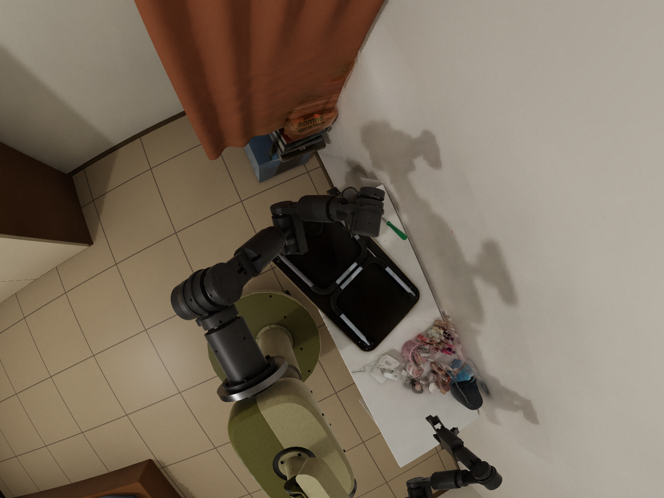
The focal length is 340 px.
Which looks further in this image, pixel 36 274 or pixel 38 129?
pixel 36 274

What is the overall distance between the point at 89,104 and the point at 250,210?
1126 mm

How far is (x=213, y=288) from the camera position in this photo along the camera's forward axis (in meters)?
0.612

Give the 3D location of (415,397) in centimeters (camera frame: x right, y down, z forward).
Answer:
(36.5, 64.7, 136.7)

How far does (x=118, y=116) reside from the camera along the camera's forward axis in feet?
5.082

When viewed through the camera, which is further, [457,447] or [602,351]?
[457,447]

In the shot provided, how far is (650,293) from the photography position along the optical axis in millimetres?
438

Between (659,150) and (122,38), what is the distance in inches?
66.24

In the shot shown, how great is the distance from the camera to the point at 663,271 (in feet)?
1.307

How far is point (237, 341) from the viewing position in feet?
2.117

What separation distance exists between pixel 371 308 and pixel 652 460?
1.120m

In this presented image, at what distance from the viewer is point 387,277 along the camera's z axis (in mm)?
1350

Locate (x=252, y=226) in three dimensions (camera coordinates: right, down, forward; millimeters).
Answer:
(-477, -133, 2026)

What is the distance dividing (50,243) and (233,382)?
1416 mm

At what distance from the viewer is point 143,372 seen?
184.9 centimetres

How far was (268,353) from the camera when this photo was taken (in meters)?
1.227

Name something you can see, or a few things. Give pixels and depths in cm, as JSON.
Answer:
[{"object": "white electronic box", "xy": [387, 364], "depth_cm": 131.3}, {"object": "orange plastic bag", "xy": [301, 124], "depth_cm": 140.8}]
